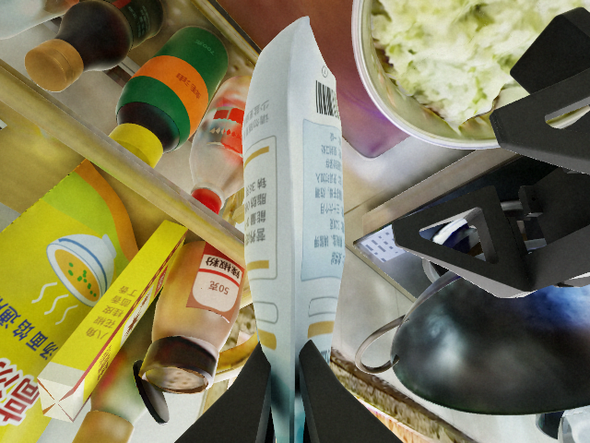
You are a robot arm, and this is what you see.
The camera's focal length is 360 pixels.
Distance of the spot at (366, 425) from the lens (inches)?
Answer:
Along the camera's viewing axis, the spot at (366, 425) is 2.5 in out.
Work out how far the spot at (414, 201) is from the dark sauce bottle at (90, 48). Give it in inches.
Answer:
The spot at (414, 201) and the dark sauce bottle at (90, 48) sit about 17.6 in from each other.
What's the camera's distance to the green bottle at (169, 96) (inches)?
Answer:
In this image, the depth of the green bottle at (169, 96) is roughly 13.3 in.
Estimate how far from the lens the dark sauce bottle at (90, 48) is. Give it in inches.
Answer:
From where the picture was taken, the dark sauce bottle at (90, 48) is about 12.7 in away.
